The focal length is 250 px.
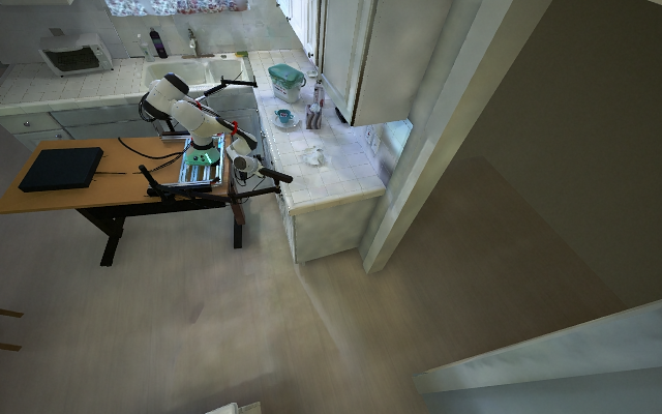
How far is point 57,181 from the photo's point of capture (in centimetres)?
146.3

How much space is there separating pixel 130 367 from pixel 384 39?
94.90 inches

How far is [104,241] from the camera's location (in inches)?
85.70

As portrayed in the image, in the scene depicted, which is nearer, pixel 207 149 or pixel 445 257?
pixel 207 149

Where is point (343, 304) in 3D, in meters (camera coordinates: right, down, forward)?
(0.106, 0.803, 2.055)

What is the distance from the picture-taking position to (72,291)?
1925mm

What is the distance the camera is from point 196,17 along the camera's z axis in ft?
7.070

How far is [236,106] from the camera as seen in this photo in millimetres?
2247

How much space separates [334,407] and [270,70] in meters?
2.427

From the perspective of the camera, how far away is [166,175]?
1635 mm

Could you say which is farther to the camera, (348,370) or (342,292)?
(342,292)

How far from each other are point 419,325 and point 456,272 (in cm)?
64.4

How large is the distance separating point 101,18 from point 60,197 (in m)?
1.521

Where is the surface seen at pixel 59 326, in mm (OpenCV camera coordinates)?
(-1936, 852, 1784)

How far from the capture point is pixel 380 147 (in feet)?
5.084

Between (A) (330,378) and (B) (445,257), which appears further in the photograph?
(B) (445,257)

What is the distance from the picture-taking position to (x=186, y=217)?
7.832ft
